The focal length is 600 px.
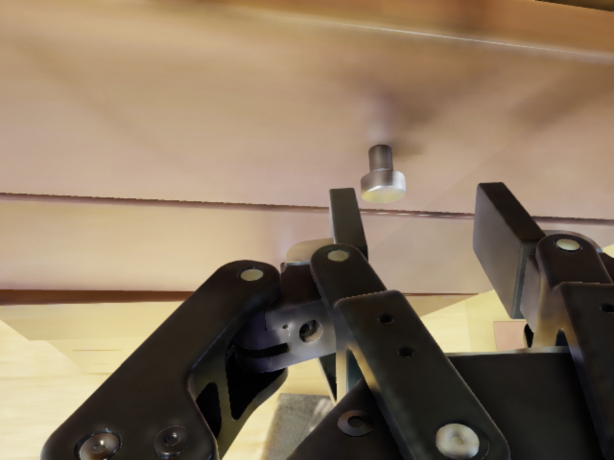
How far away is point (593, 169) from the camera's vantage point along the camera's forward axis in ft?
0.73

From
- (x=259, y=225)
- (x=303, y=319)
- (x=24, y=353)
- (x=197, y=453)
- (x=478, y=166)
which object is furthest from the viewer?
(x=24, y=353)

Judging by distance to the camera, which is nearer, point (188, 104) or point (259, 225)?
point (188, 104)

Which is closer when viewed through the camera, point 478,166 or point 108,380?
point 108,380

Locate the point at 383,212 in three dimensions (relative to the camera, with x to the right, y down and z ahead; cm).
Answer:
(3.4, -0.8, 26.4)

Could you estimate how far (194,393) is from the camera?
97 mm

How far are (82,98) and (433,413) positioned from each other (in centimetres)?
12.6

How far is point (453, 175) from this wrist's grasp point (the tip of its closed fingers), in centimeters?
6.0

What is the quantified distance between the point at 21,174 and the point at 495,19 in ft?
0.53

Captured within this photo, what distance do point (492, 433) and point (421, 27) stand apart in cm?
9.7

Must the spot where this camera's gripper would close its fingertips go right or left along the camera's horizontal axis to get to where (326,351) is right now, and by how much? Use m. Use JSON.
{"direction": "left", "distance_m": 0.026}

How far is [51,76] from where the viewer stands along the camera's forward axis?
14.8 cm

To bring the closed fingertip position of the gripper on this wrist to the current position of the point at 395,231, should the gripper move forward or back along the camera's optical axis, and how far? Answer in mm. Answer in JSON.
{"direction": "forward", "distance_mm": 117}

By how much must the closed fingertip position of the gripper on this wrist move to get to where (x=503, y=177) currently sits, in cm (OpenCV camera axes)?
(4.5, -1.6, 5.6)

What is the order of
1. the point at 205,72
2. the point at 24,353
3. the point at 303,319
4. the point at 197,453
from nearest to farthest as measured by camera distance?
the point at 197,453, the point at 303,319, the point at 205,72, the point at 24,353

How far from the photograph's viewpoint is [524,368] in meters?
0.10

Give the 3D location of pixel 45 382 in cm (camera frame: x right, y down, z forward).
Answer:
(-47.6, 27.8, 108.3)

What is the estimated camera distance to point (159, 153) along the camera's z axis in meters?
0.19

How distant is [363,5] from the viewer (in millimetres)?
136

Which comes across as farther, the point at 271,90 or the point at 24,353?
the point at 24,353

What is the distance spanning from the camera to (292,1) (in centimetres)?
13.2

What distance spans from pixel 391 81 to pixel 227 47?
0.04 meters

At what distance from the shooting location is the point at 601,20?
15.4 cm

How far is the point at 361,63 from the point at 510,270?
0.205 feet

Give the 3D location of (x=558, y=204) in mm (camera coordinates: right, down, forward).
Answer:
(111, -11, 262)

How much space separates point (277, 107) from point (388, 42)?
0.04 metres

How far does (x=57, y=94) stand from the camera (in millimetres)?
156
